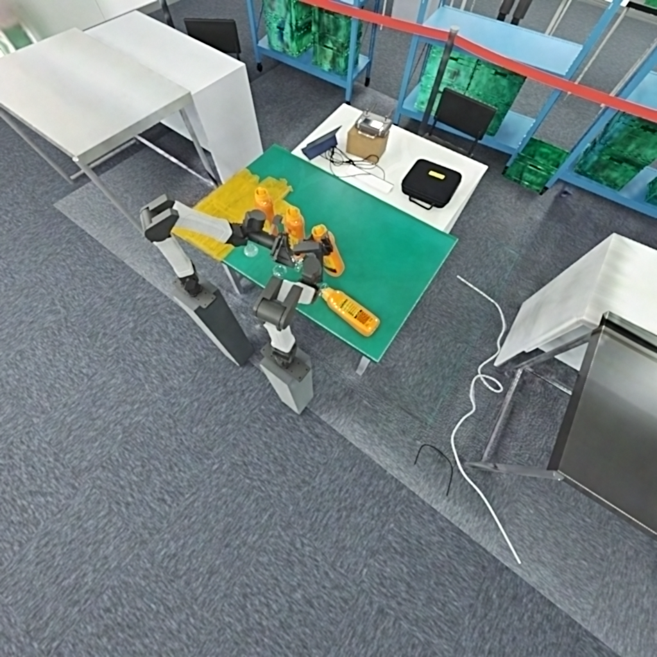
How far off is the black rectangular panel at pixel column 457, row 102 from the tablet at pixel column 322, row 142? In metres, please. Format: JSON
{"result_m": 1.10}
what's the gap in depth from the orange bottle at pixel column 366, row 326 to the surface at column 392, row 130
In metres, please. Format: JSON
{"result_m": 0.65}
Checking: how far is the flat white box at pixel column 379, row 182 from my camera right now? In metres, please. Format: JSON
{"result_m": 1.62}
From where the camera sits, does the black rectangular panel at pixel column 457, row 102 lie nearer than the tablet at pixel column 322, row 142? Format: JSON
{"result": false}
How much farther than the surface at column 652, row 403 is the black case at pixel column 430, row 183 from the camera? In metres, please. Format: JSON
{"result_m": 0.38}
